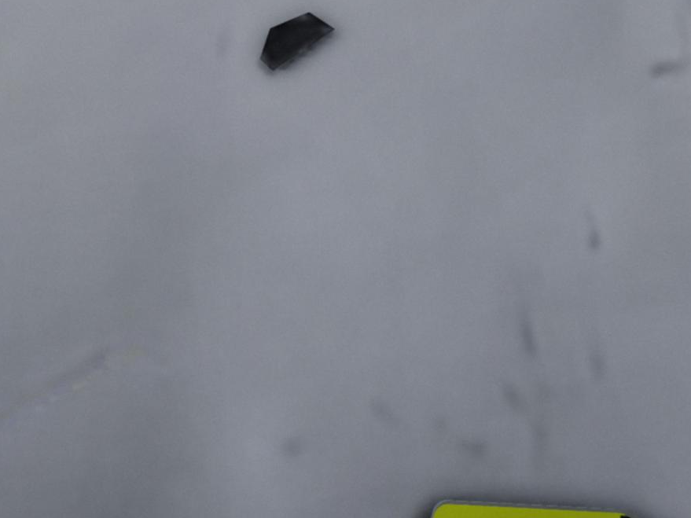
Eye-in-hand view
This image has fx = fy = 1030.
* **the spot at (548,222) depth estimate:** 13.2 cm
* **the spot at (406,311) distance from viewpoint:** 13.1 cm
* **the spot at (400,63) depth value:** 13.5 cm
